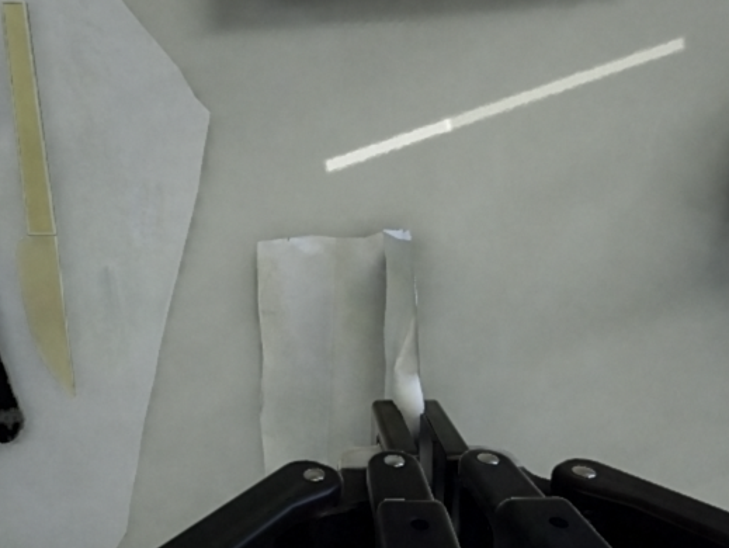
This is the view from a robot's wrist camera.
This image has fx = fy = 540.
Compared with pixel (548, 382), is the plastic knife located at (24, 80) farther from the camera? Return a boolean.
False

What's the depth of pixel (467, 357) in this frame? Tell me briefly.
234 mm or so.

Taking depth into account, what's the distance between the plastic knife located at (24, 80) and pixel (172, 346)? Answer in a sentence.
It comes to 113 mm.

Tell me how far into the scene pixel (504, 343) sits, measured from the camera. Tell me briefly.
Maybe 235 mm.

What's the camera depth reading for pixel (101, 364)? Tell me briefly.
Close to 215 mm.

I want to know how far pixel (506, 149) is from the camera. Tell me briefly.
Estimated at 225 mm.

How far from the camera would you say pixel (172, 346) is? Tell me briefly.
About 219 mm from the camera.

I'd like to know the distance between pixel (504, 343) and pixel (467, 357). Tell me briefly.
Somewhere around 17 mm.

